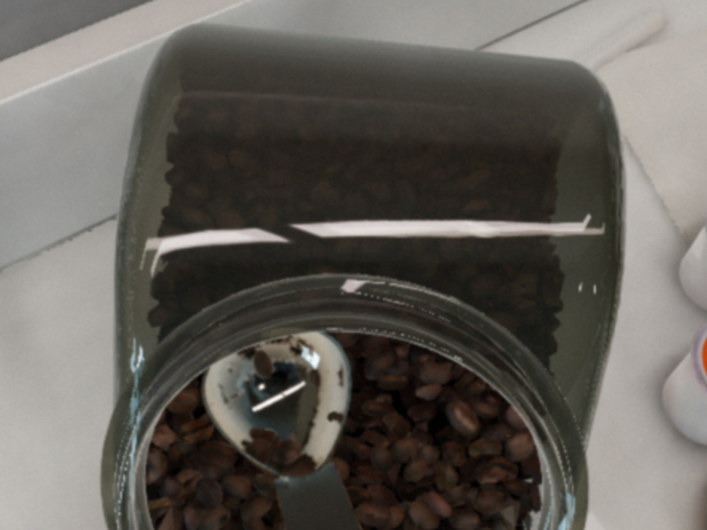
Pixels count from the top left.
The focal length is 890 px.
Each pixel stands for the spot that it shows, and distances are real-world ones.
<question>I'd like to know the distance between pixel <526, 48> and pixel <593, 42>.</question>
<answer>approx. 3.8 cm</answer>
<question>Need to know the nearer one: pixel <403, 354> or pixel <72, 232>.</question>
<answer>pixel <403, 354></answer>
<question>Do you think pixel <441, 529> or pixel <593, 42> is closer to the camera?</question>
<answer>pixel <441, 529></answer>
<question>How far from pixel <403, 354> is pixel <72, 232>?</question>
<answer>approx. 19.8 cm</answer>
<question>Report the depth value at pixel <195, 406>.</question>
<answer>approx. 29.1 cm</answer>
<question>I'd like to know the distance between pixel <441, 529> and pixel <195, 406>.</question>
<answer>approx. 9.0 cm</answer>
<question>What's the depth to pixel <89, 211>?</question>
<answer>approx. 42.0 cm</answer>
